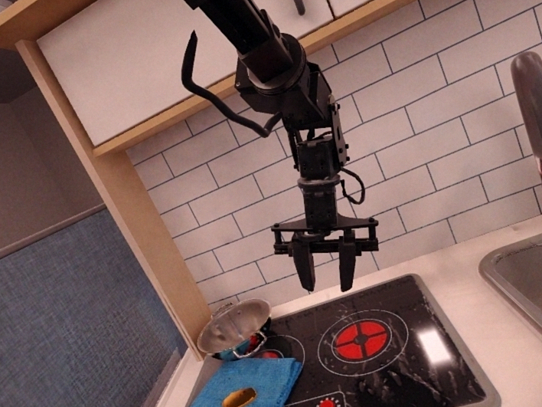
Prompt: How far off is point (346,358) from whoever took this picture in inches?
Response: 12.8 inches.

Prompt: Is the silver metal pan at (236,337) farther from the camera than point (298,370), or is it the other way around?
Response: The silver metal pan at (236,337).

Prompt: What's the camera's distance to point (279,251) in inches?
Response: 13.4 inches.

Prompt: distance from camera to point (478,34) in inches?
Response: 14.7 inches.

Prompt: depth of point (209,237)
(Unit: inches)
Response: 18.6 inches.

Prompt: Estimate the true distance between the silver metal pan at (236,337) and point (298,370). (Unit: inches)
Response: 5.2 inches.

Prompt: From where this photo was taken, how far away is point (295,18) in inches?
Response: 13.1 inches.

